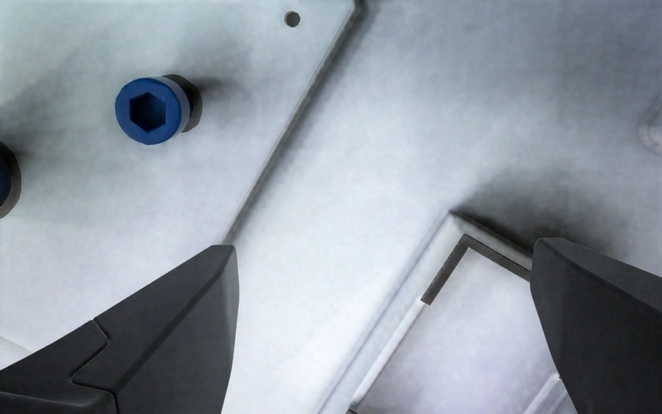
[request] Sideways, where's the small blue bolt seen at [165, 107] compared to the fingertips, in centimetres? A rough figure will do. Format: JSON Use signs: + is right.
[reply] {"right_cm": -4}
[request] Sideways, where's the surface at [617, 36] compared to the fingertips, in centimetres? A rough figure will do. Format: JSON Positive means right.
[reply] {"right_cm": 6}
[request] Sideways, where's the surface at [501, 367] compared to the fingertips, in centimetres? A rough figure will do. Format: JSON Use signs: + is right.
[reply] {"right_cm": 3}
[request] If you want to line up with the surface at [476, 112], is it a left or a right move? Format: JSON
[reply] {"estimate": "right"}
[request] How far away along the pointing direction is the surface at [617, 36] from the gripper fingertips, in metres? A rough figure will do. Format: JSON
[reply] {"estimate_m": 0.05}
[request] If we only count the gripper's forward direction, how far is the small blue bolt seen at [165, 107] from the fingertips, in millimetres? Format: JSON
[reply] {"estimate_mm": 21}
